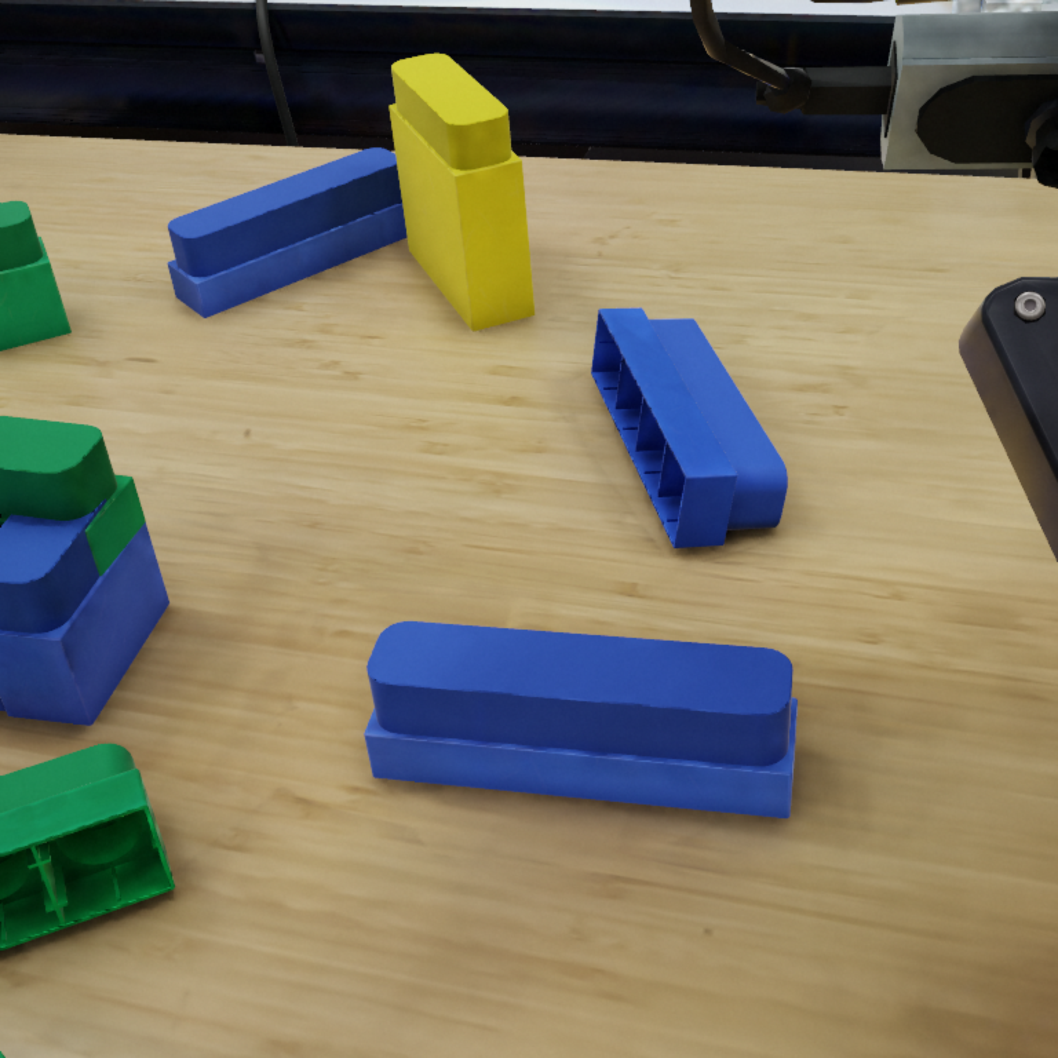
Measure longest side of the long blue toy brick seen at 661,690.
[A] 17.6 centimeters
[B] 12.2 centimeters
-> [B] 12.2 centimeters
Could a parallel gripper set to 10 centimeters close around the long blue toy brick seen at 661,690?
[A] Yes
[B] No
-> [A] Yes
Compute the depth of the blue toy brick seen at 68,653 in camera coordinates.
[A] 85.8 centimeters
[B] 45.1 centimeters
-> [B] 45.1 centimeters
